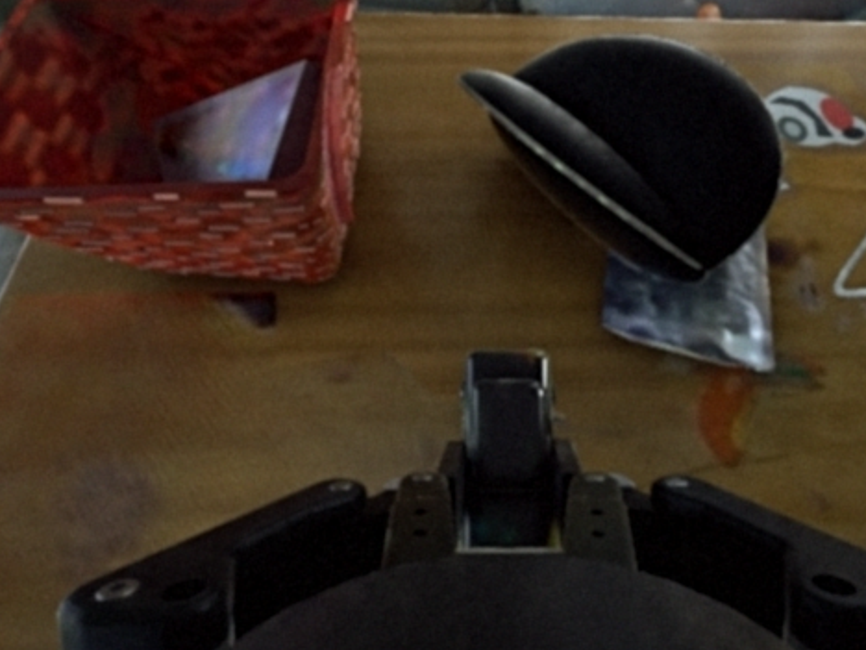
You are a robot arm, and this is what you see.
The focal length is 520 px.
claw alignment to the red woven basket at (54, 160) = 194 mm left, then 115 mm up
